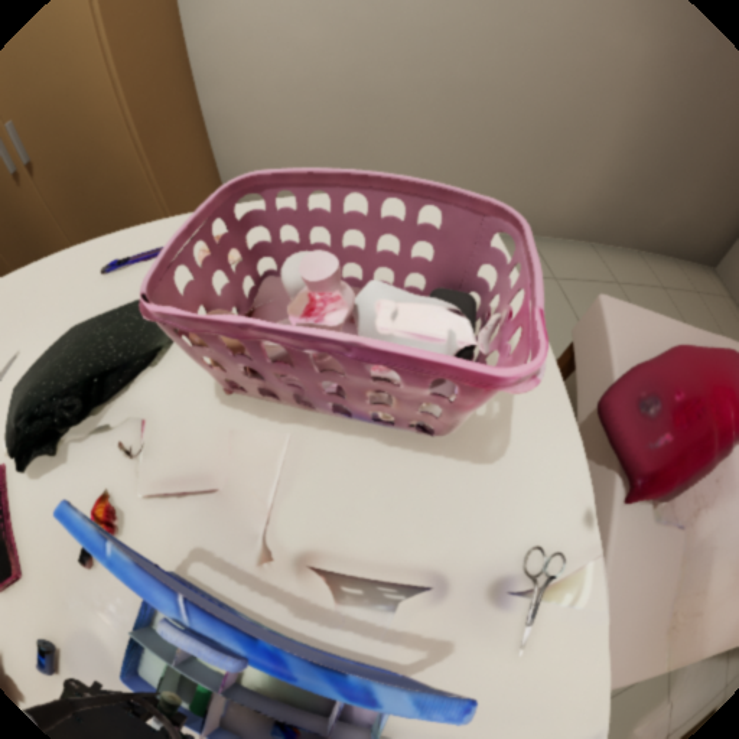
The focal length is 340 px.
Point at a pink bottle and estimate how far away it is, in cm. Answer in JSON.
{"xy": [328, 300], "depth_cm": 20.0}
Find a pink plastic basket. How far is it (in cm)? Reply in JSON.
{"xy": [462, 243], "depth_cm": 26.3}
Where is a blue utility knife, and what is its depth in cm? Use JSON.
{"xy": [124, 261], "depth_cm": 37.9}
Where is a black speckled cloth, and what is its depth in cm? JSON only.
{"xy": [113, 351], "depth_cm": 28.5}
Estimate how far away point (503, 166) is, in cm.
124.2
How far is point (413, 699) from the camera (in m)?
0.07
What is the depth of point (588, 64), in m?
0.74
